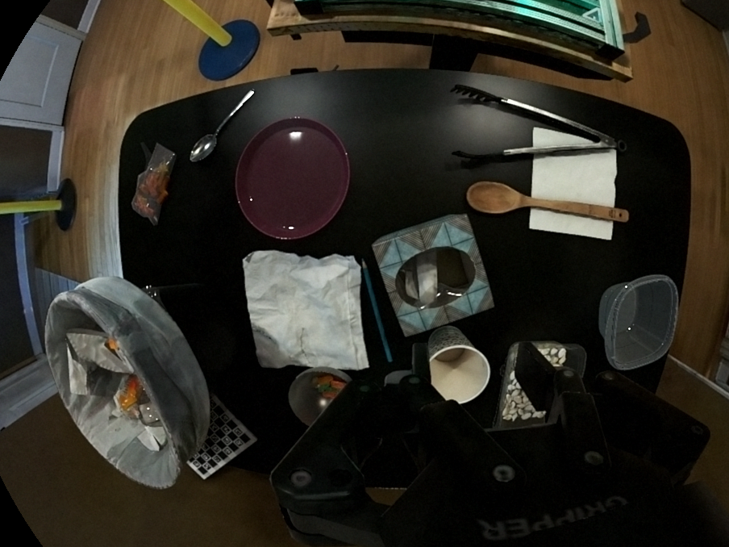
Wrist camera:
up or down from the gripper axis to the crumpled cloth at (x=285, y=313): Down
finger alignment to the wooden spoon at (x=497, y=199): Right 103 millimetres, up 102 millimetres
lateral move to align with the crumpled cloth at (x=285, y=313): Left 232 millimetres
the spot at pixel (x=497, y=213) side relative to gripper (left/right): Right
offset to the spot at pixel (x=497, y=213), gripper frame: Right 102 millimetres, up 81 millimetres, forward 305 millimetres
